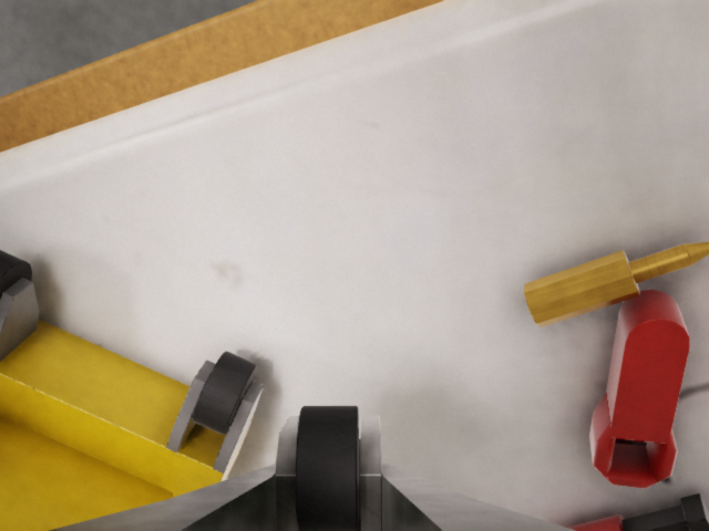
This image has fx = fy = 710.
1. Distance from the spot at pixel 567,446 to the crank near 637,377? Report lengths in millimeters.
46 mm
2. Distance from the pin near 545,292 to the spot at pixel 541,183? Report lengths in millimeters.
30 mm
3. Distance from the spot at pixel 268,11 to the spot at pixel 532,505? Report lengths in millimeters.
181 mm
